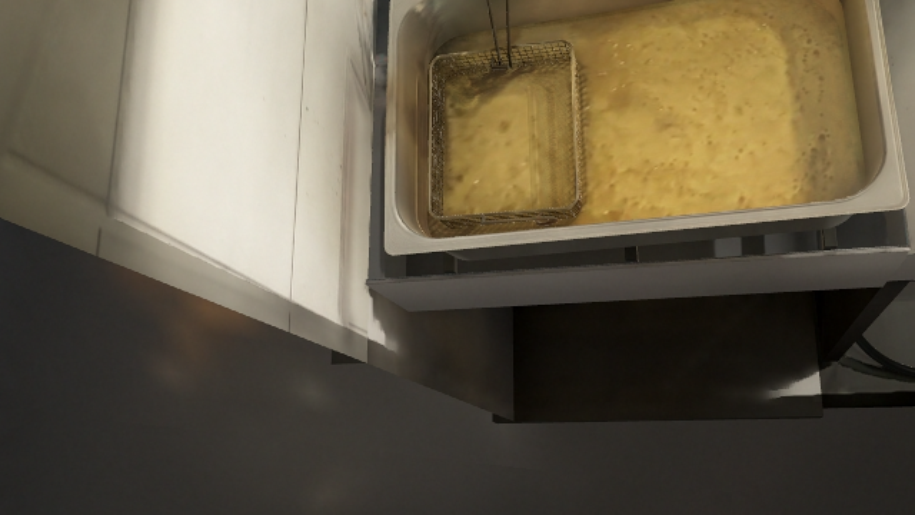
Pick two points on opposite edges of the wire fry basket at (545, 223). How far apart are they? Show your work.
Real span ~ 18.2 cm
Opposite edges: (428, 114), (580, 114)
Span in the image = 580 - 428 = 152 px
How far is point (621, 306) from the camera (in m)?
1.95
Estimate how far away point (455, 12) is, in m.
1.06
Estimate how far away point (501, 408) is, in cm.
183.8
